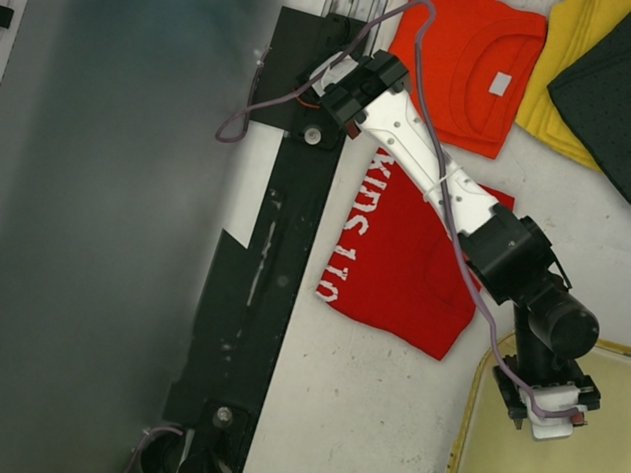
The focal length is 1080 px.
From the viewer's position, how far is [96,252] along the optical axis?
1649 millimetres

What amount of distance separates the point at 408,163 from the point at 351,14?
554 mm

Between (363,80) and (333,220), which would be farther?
(333,220)

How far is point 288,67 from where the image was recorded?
1.630m

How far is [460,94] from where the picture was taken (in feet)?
5.242

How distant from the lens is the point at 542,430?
3.676 feet

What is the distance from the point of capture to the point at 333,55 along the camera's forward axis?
147.1 cm

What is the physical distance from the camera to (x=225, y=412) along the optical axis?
5.256ft

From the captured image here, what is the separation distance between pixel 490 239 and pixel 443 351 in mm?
470

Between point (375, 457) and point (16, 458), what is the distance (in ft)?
1.787

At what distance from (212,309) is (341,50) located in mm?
440

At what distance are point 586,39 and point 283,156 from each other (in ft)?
1.560

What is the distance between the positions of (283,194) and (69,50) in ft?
1.322

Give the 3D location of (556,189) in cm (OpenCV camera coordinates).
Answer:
(35.5, -6.9, 159.3)

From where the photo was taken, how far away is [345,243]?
1604 mm

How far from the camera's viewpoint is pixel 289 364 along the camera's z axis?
161.4cm

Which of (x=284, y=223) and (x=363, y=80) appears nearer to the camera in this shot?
(x=363, y=80)

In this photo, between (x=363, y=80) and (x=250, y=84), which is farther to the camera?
(x=250, y=84)

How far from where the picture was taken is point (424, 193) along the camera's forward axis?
1159mm

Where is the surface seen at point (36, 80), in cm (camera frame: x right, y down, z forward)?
(-43.1, -24.2, 167.3)

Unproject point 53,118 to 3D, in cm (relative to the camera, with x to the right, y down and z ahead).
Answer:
(-40.3, -18.2, 166.7)
